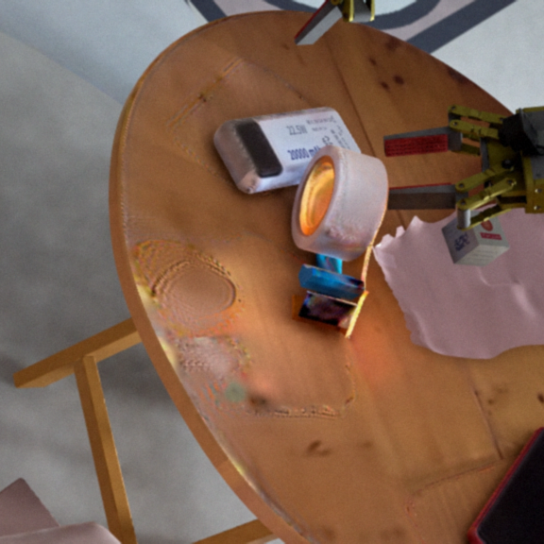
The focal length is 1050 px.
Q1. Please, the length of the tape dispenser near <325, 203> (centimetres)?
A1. Around 15.5cm, longest side.

